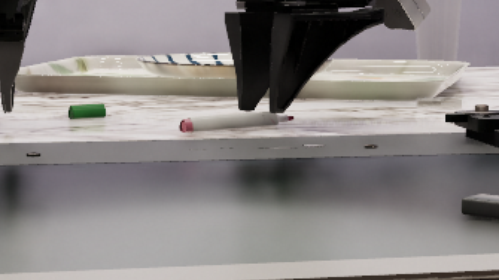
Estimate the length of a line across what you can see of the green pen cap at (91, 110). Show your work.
Actual span ≈ 3.2 cm
Endpoints: (68, 112), (105, 110)
Apparent span = √((105 - 68)² + (112 - 110)²) = 37 px
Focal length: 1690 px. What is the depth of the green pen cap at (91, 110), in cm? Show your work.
Distance = focal length · actual span / apparent span = 1690 · 3.2 / 37 = 146.2 cm
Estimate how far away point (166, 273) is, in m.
0.744
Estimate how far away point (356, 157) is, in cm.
116.1
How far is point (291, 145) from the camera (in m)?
1.229
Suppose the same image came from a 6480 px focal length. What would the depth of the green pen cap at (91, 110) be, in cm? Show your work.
Distance = focal length · actual span / apparent span = 6480 · 3.2 / 37 = 560.4 cm
